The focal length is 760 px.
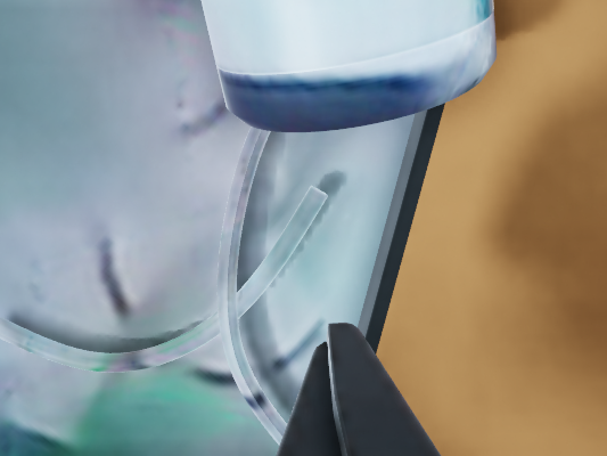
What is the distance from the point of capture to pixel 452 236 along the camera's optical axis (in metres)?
0.12

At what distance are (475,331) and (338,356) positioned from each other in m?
0.05

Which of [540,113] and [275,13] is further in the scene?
[540,113]

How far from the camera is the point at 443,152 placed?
0.381 ft

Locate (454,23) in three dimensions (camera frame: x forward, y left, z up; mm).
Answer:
(89, -18, 24)

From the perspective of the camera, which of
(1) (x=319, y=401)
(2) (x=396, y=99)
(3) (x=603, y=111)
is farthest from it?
(3) (x=603, y=111)

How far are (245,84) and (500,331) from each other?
0.06 metres

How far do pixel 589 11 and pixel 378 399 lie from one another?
0.07 meters

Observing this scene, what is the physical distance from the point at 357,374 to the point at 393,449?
0.01m

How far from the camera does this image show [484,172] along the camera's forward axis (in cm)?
11.6

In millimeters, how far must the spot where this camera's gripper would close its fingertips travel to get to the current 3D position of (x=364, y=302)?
45

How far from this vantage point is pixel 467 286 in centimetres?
11.8

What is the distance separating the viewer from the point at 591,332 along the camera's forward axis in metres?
0.12

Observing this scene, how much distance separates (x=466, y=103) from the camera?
4.53 inches

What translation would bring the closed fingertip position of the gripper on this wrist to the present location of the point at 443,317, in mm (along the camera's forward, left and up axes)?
(31, -18, 3)

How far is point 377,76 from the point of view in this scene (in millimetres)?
89

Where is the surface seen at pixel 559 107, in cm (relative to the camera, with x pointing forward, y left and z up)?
(11.3, -3.8, 1.8)

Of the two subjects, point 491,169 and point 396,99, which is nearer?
point 396,99

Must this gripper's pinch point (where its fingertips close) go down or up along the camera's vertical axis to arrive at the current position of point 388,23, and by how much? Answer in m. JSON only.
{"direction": "up", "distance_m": 0.040}

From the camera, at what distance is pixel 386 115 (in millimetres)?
92

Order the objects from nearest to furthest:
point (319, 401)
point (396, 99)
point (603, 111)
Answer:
point (319, 401) → point (396, 99) → point (603, 111)

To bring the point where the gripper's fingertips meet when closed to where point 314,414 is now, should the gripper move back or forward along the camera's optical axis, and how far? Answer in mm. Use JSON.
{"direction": "back", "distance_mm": 21}

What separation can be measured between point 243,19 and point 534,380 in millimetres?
71

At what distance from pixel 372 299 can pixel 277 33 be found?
0.05 metres

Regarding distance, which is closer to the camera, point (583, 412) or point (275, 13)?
point (275, 13)

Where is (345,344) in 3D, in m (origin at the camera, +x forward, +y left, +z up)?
(0.075, -0.004, -0.012)

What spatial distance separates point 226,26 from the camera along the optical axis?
94mm
